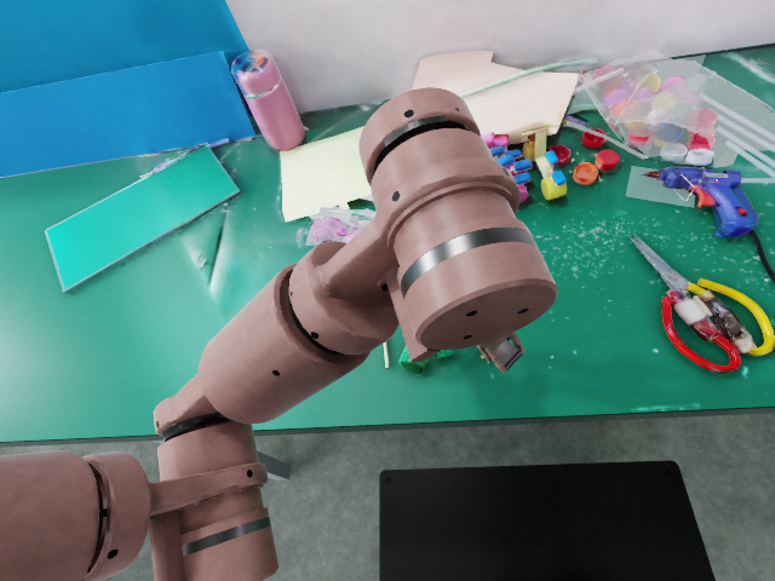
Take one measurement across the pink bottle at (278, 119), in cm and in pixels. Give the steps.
Physical span ≈ 10.5 cm
Opposite edges: (266, 93), (292, 148)
Span in the image = √((292 − 266)² + (148 − 93)²) = 61 px
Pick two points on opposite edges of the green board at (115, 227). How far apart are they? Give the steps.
Physical span ≈ 32.0 cm
Opposite edges: (54, 263), (222, 165)
Span in the image = √((222 − 54)² + (263 − 165)²) = 194 px
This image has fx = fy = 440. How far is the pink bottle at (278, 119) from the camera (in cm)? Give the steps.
Distance from the camera = focal length × physical span ÷ span in the image = 440 × 10.5 ÷ 61 = 75.7 cm
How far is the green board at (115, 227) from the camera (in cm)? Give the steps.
Distance from the camera = focal length × physical span ÷ span in the image = 440 × 32.0 ÷ 194 = 72.6 cm
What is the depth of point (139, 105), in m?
0.78
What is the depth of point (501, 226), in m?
0.15
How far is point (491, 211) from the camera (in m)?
0.16
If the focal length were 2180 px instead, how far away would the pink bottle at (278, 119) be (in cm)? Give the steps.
Distance from the camera = focal length × physical span ÷ span in the image = 2180 × 10.5 ÷ 61 = 375.2 cm
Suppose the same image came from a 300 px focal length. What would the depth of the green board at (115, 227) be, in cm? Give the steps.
Distance from the camera = focal length × physical span ÷ span in the image = 300 × 32.0 ÷ 194 = 49.5 cm
